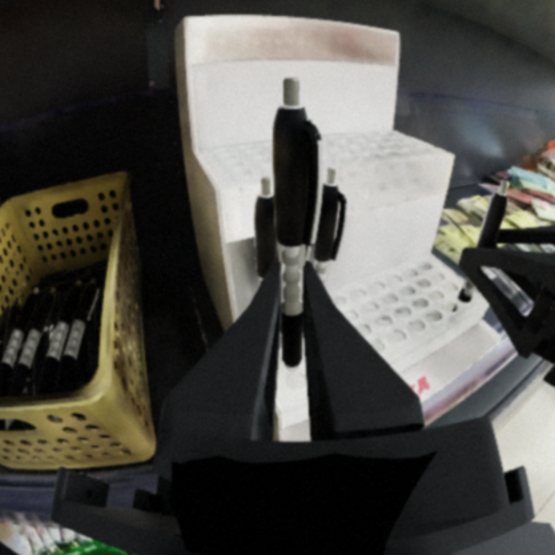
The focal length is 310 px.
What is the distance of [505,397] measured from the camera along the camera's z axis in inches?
18.38

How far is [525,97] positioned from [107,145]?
0.900m

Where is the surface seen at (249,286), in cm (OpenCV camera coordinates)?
(-1.7, 0.6, 19.1)

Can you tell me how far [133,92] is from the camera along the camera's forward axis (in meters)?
0.291

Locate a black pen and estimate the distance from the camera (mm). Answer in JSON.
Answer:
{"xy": [289, 180], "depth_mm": 92}

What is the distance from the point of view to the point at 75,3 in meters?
0.195

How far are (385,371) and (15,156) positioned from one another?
43.8cm

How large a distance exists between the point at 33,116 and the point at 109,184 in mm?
137

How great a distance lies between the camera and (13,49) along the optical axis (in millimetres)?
195

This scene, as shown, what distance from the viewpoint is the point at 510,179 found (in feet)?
2.007

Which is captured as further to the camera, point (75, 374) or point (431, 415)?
point (431, 415)

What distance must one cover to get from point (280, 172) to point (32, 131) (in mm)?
370

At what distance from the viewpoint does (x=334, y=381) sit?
0.065 meters

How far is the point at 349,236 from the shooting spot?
200 millimetres

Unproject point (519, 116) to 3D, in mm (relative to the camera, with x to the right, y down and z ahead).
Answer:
(615, -379, 543)

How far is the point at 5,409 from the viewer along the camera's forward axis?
0.100m

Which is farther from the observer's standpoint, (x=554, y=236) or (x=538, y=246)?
(x=538, y=246)

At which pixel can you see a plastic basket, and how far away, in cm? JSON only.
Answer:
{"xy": [109, 415], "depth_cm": 13.5}

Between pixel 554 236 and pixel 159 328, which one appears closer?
pixel 554 236
